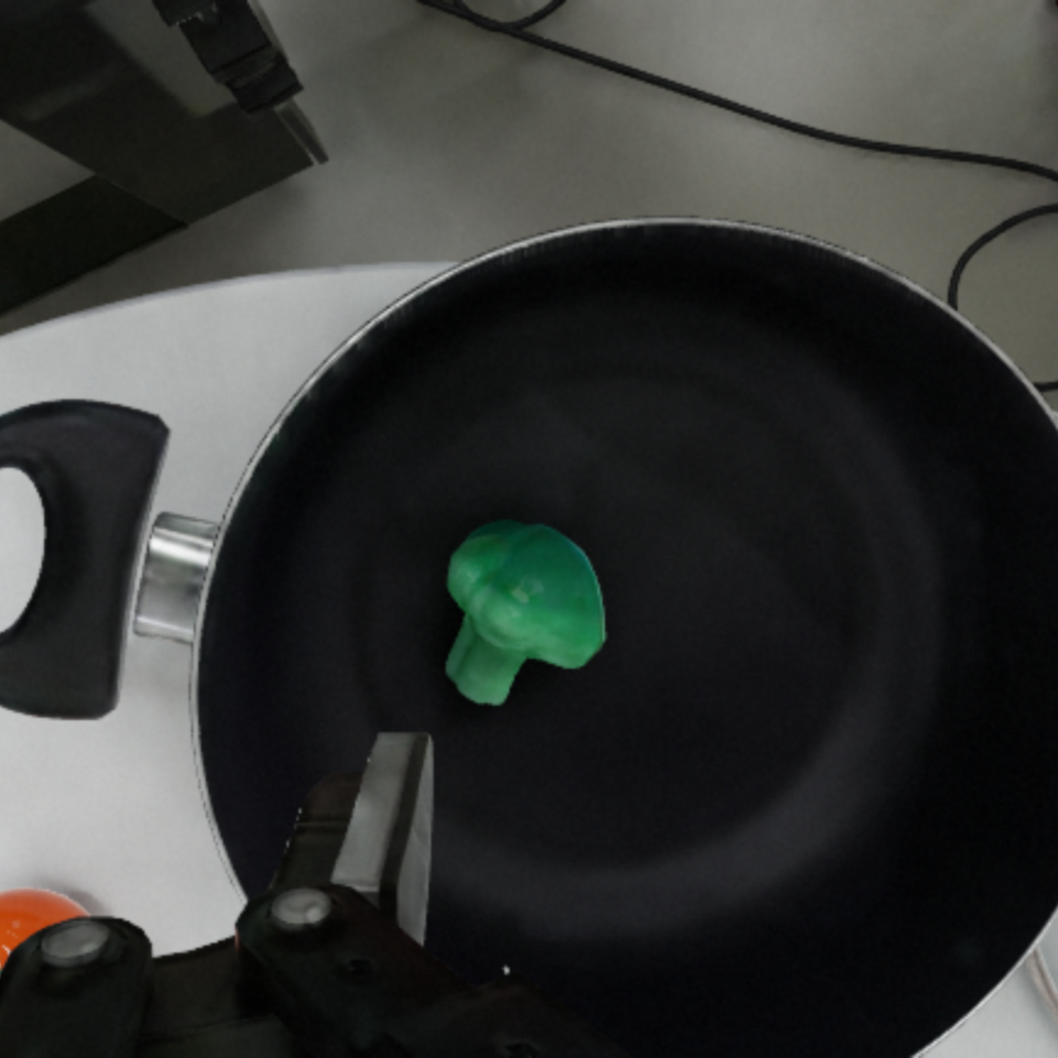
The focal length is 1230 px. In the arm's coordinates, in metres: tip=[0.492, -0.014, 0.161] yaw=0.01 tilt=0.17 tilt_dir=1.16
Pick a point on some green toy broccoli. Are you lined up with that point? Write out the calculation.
Green toy broccoli: at (525, 596)
Spot straight below the gripper: (572, 524)
Error right in the picture ~ -0.018 m
Error up in the picture ~ -0.015 m
Picture right, in the arm's axes = (cos(yaw), sin(yaw)) = (cos(0.01), sin(0.01)) = (1.000, 0.010)
Picture up, in the arm's axes = (-sin(yaw), cos(yaw)) = (-0.010, 1.000)
Move = error right * picture right + error up * picture up = -0.018 * (1.000, 0.010) + (-0.015) * (-0.010, 1.000) = (-0.018, -0.015) m
Goal = tip + move = (0.492, -0.014) + (-0.018, -0.015) = (0.474, -0.029) m
Distance to move = sqrt((-0.018)**2 + (-0.015)**2) = 0.023 m
Lined up (within 0.02 m)? 0.023 >= 0.02, so no
